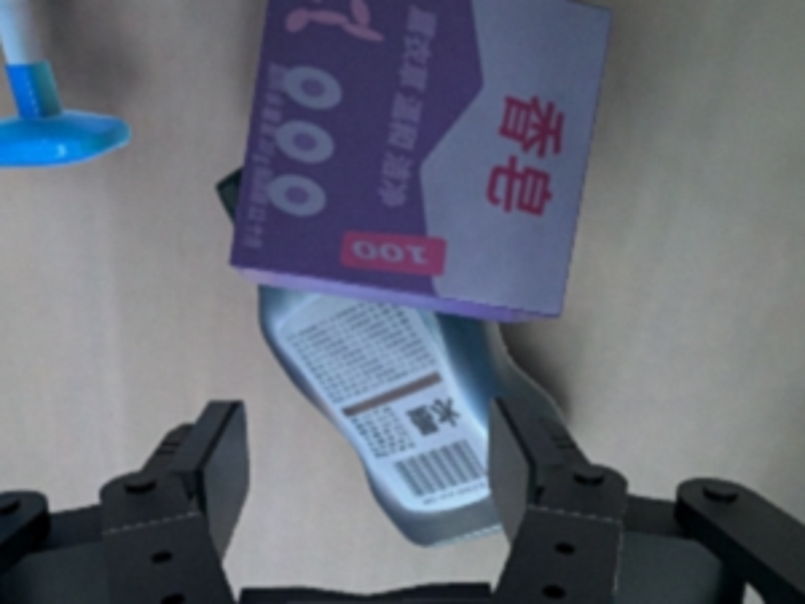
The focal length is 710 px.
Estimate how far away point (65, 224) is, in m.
0.249
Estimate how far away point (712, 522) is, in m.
0.099
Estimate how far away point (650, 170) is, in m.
0.191
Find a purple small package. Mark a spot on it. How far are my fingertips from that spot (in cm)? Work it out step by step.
Where the fingertips would meet: pixel (368, 446), depth: about 15.4 cm
Purple small package: pixel (382, 81), depth: about 14.3 cm
Forward = object depth - fingertip depth = 14.3 - 15.4 = -1.1 cm
Right of the fingertips: about 0.3 cm
Down from the fingertips: about -7.5 cm
Distance = sqrt(forward^2 + right^2 + down^2) = sqrt((-1.1)^2 + 0.3^2 + (-7.5)^2) = 7.6 cm
